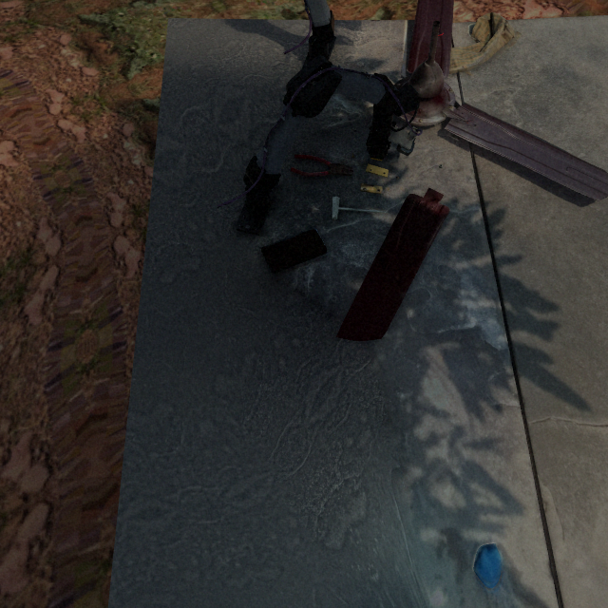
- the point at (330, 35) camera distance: 2.22 m.
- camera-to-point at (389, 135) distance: 2.03 m.
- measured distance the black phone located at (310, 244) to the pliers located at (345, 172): 0.27 m.
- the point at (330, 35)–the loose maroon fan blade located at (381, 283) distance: 0.84 m.
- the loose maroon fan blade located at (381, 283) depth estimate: 1.91 m.
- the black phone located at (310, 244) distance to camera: 1.97 m.
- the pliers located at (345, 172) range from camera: 2.10 m.
